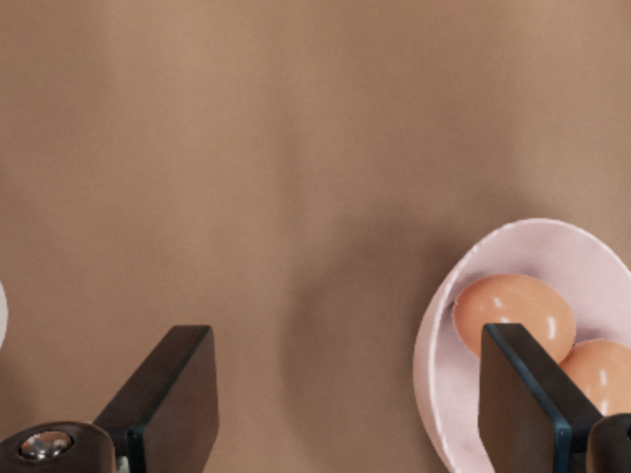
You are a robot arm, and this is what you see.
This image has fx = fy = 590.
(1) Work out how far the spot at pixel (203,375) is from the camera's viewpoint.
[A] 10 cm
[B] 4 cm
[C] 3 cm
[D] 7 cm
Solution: [A]
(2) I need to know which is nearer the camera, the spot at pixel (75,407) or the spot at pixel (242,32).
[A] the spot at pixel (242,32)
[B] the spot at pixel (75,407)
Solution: [B]
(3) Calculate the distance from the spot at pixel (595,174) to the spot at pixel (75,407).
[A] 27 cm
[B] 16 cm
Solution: [A]
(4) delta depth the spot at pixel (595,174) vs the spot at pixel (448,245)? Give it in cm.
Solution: 5 cm
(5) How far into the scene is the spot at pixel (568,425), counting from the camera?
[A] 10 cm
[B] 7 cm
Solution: [B]
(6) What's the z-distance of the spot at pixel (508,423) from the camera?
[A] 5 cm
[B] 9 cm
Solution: [B]
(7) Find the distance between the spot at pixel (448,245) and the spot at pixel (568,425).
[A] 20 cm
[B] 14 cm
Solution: [A]
